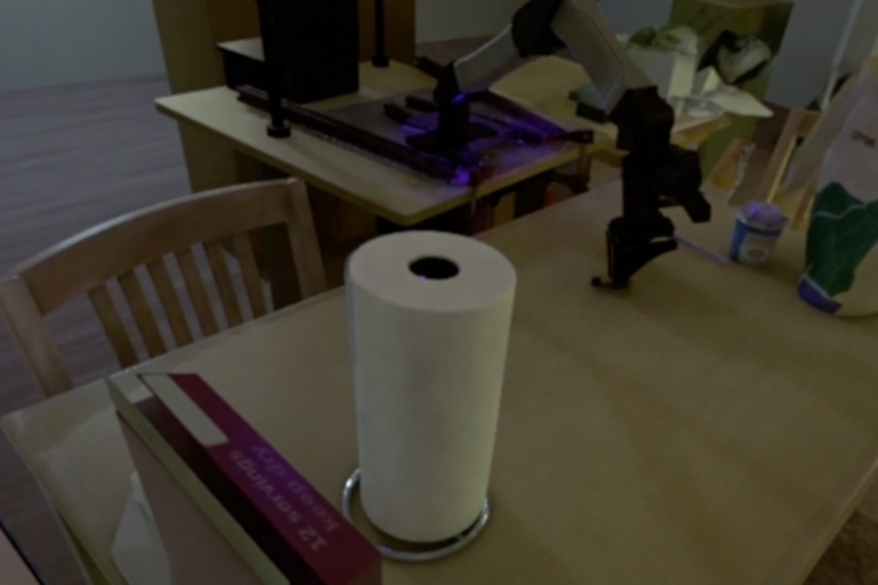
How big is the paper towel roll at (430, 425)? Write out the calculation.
Actual span ≈ 29.9 cm
Edges: (430, 231), (430, 541)
Apparent span = 541 - 231 = 310 px
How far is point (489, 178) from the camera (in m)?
1.291
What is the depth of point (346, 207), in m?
2.639
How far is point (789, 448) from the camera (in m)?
0.851
